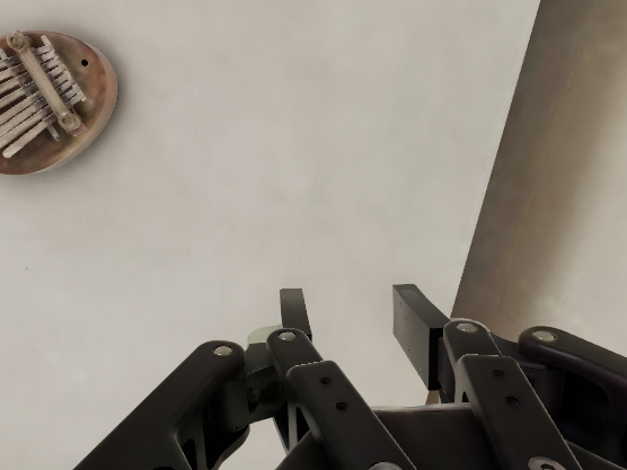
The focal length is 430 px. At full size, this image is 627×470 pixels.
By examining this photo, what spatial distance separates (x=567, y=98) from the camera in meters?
0.279

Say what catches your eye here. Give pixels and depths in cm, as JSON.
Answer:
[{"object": "brown kalimba", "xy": [20, 96], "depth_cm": 16.0}]

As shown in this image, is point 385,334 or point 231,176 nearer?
point 231,176

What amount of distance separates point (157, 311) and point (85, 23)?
5.42 inches

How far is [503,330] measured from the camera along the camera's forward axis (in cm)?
29.0

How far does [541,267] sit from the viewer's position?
0.269 m

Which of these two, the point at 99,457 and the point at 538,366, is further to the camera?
the point at 538,366

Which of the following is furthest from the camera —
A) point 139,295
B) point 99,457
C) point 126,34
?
point 139,295

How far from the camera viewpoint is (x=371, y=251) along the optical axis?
0.722 feet

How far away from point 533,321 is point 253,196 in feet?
0.591

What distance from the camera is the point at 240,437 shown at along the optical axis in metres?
0.115

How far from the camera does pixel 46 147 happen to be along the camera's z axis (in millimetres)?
171

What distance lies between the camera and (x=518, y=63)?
0.207 metres

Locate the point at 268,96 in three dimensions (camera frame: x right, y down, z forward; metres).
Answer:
(-0.021, -0.063, 0.196)

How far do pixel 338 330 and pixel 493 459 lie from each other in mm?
150

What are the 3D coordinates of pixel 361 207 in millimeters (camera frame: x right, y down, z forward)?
(22, -13, 214)

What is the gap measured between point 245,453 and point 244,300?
91mm

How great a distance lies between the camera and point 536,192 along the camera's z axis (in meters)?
0.289
